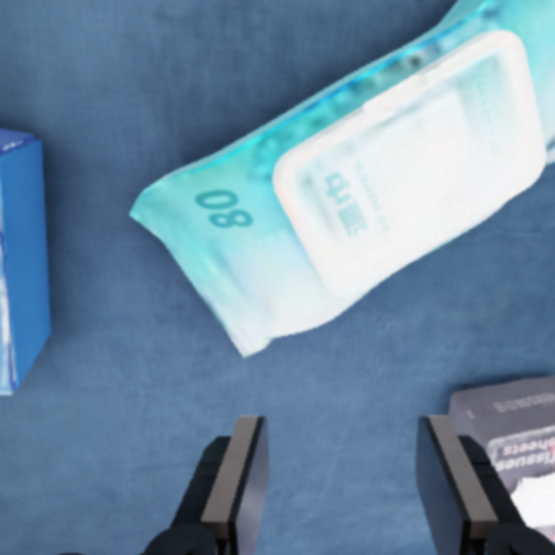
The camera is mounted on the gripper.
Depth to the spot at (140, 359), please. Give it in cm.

24.1 centimeters.

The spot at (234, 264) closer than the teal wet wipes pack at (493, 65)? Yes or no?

No.

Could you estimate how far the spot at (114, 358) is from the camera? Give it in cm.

23.9 centimeters.

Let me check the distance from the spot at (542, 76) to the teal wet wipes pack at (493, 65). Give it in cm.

2.5 centimeters.

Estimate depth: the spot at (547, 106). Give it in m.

0.161 meters.

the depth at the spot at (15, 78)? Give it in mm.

182 millimeters.

